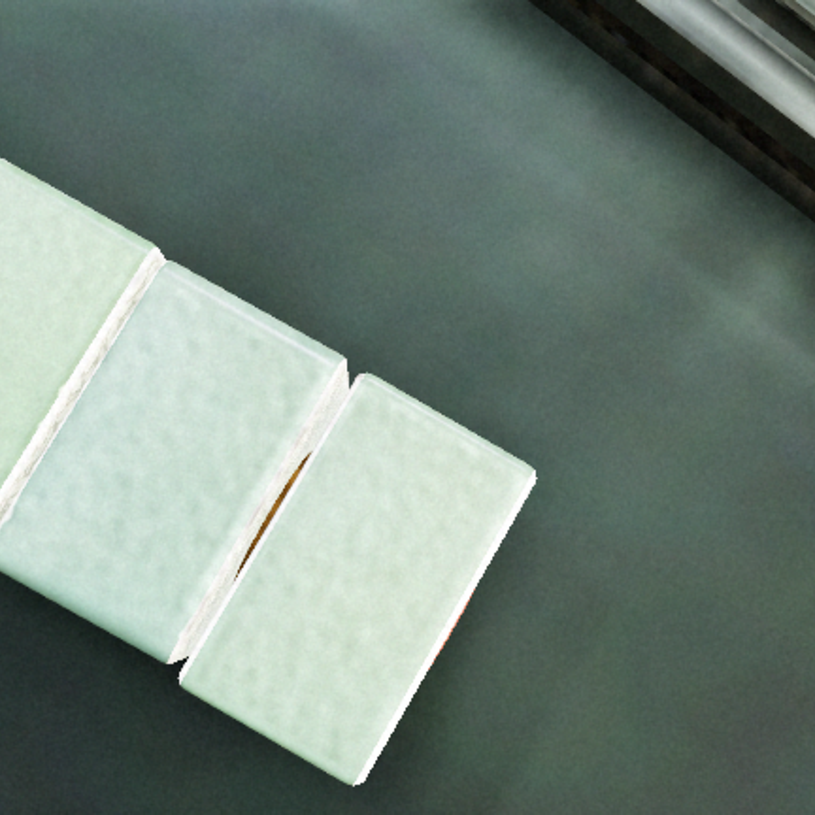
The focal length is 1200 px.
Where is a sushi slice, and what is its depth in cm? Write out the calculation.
Pixel: (321, 580)
Endpoints: (266, 736), (451, 420)
Size in pixels = √((451 − 266)² + (736 − 420)²) = 366 px
Actual size ≈ 3.7 cm
Distance = focal length × actual size / size in pixels = 1200 × 3.7 / 366 = 12.1 cm
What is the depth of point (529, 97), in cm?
17.0
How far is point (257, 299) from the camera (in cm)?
16.3
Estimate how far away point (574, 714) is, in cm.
15.8
